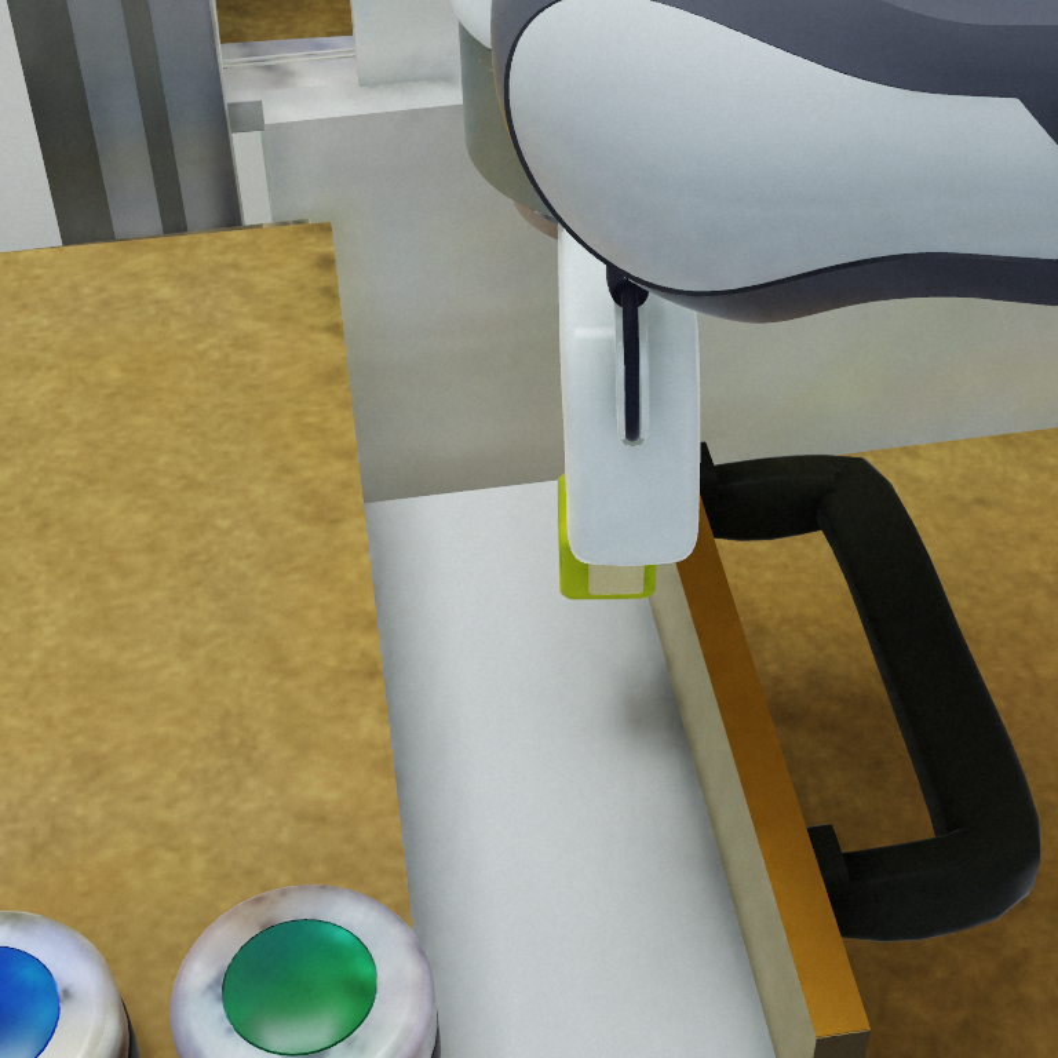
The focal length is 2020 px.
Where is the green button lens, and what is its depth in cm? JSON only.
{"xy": [303, 995], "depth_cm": 52.1}
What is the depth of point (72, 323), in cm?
76.8
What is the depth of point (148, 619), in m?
0.664
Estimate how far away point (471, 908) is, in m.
0.717
